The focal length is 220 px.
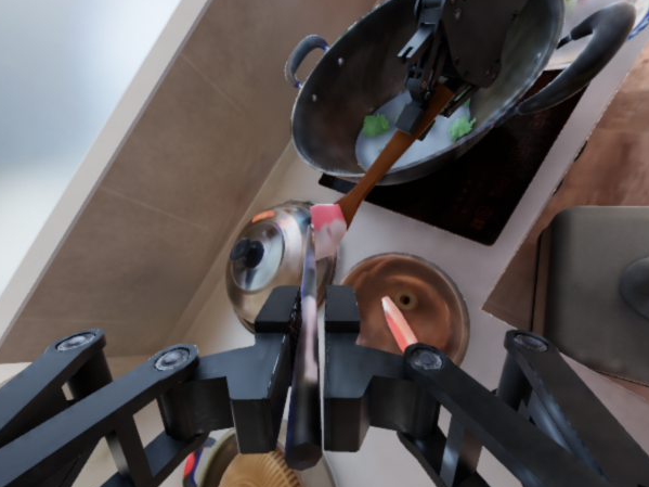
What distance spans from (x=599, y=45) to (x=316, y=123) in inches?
14.04

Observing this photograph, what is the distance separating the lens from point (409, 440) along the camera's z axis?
38mm

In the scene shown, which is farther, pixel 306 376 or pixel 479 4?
pixel 479 4

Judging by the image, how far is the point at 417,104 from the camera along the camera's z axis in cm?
17.7

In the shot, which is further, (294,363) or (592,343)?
(592,343)

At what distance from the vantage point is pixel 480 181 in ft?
1.076

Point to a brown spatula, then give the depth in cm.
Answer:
(392, 153), 20.0 cm

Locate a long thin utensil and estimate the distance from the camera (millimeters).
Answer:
[306, 380], 46 millimeters

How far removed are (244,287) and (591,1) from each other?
0.812m

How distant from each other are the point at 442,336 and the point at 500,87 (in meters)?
0.363

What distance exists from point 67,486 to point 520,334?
8.2cm

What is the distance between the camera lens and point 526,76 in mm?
253

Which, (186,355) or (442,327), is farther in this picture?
(442,327)

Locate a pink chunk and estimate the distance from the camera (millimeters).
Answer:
(334, 222), 240 millimeters

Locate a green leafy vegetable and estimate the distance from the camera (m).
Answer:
[376,126], 0.461 m

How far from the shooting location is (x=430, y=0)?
0.461ft

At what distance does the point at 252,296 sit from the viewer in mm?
479

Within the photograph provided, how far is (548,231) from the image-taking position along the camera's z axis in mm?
732

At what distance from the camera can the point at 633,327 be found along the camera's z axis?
20.95 inches

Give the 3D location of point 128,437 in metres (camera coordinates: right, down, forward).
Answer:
(-0.027, 0.027, 0.031)

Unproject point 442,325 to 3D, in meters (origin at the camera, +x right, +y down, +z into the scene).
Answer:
(0.181, 0.127, 0.331)
